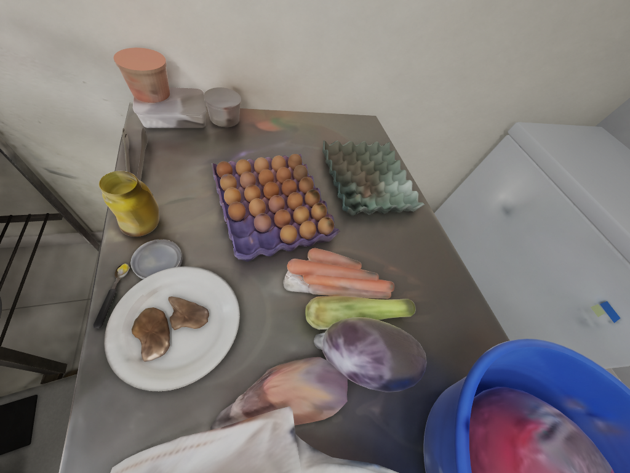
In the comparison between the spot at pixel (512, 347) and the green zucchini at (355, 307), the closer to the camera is the spot at pixel (512, 347).
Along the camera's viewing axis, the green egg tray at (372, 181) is 858 mm out.
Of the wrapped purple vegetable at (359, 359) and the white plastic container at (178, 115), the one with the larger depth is the white plastic container.
